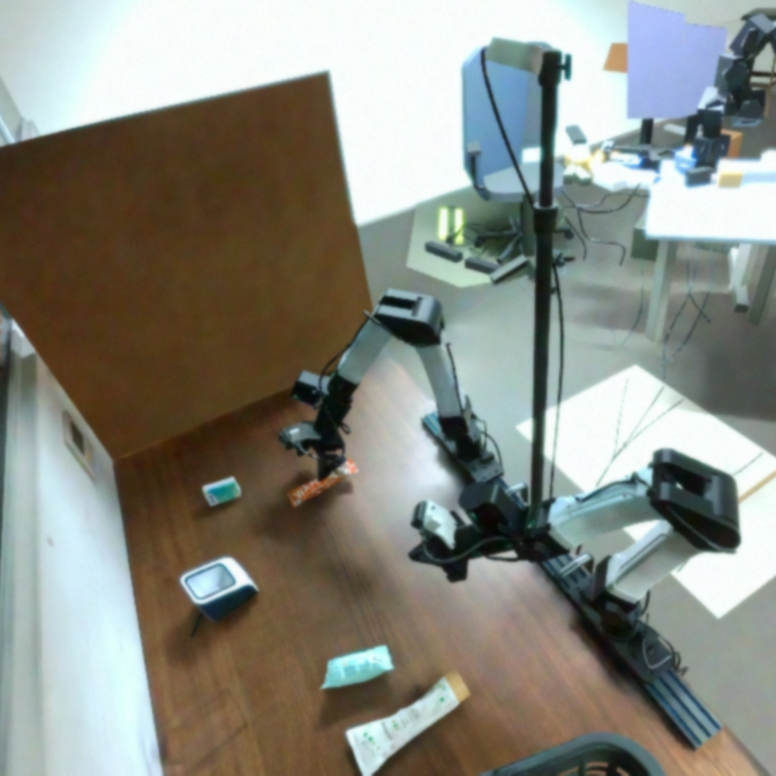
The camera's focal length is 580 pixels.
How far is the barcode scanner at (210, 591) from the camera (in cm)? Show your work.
Real size ≈ 11.0 cm
Opposite edges: (196, 569), (226, 616)
Size in pixels = √((226 − 196)² + (616 − 569)²) = 56 px
Distance from the camera = focal length × real size ÷ size in pixels = 580 × 11.0 ÷ 56 = 113.9 cm
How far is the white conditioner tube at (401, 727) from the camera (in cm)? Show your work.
Real size ≈ 20.4 cm
Opposite edges: (354, 755), (467, 690)
Size in pixels = √((467 − 354)² + (755 − 690)²) = 130 px
Distance from the camera = focal length × real size ÷ size in pixels = 580 × 20.4 ÷ 130 = 91.0 cm
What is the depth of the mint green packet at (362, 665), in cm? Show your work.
Real size ≈ 11.4 cm
Opposite edges: (326, 675), (390, 658)
Size in pixels = √((390 − 326)² + (675 − 658)²) = 66 px
Distance from the camera = focal length × real size ÷ size in pixels = 580 × 11.4 ÷ 66 = 100.2 cm
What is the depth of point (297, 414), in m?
1.597
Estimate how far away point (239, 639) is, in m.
1.114
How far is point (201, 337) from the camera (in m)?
1.473
